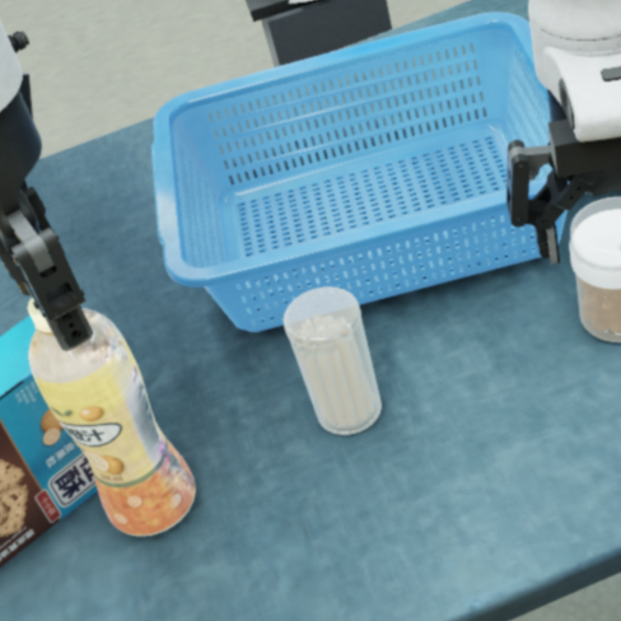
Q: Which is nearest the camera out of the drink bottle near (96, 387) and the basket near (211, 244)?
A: That's the drink bottle.
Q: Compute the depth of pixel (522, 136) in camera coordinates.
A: Roughly 1.109 metres.
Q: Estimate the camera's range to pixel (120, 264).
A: It's about 1.153 metres away.
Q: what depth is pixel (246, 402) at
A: Somewhere near 0.988 metres.
